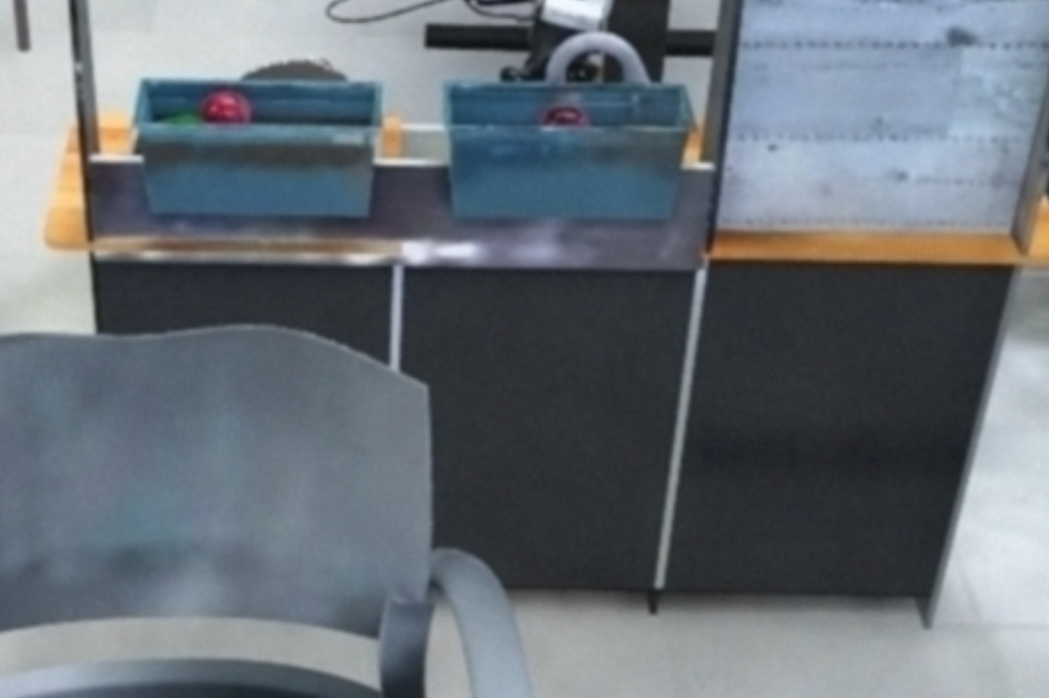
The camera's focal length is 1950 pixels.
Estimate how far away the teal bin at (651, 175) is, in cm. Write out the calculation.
True size ≈ 24.3 cm
Edges: (449, 148), (684, 151)
Size in the image = √((684 − 449)² + (151 − 148)²) = 235 px
Distance from the camera = focal length × true size ÷ size in the image = 1950 × 24.3 ÷ 235 = 201.6 cm
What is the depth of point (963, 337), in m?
2.189
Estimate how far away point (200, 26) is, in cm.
382.5
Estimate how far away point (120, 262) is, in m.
2.178
